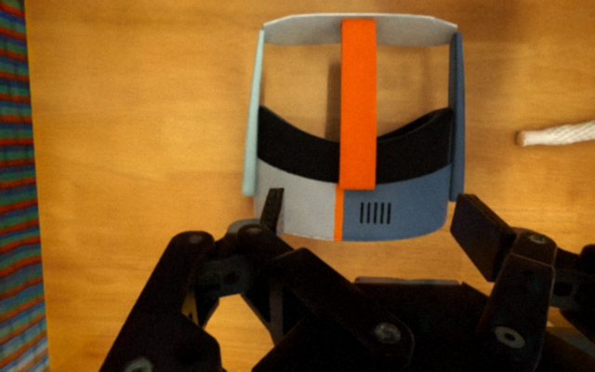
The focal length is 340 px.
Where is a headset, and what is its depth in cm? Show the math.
Position in the image: (369, 177)
Endpoints: (353, 13), (353, 241)
Apparent span = 241 − 13 = 228 px
Actual span ≈ 17.2 cm
Depth = focal length × actual span ÷ apparent span = 340 × 17.2 ÷ 228 = 25.6 cm
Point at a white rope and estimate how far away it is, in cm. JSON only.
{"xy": [573, 135], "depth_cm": 30.6}
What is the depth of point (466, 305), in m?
0.088
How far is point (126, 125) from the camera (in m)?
0.338
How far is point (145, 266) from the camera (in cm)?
36.0
